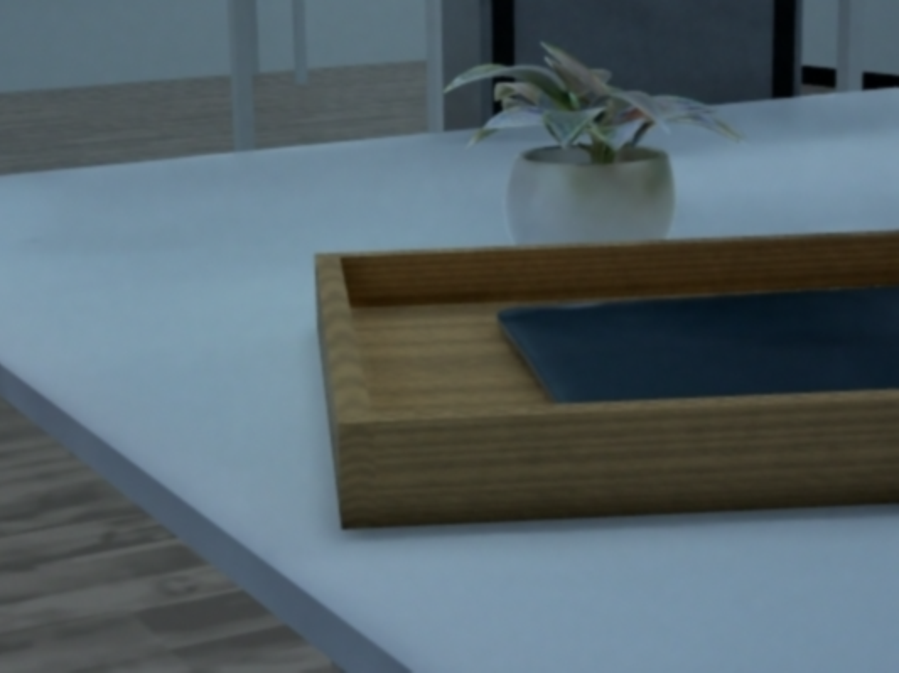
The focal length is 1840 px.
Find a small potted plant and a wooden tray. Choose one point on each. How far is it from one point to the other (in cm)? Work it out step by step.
Small potted plant: at (562, 196), depth ≈ 66.0 cm
Wooden tray: at (405, 267), depth ≈ 60.0 cm
Offset in the image plane ≈ 6.4 cm
Depth offset = 66.0 - 60.0 = 6.0 cm
Total distance = sqrt(offset in the image plane^2 + depth offset^2) = sqrt(6.4^2 + 6.0^2) = 8.8 cm
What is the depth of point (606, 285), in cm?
60.5
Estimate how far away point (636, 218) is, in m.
0.66
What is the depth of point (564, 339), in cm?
53.2
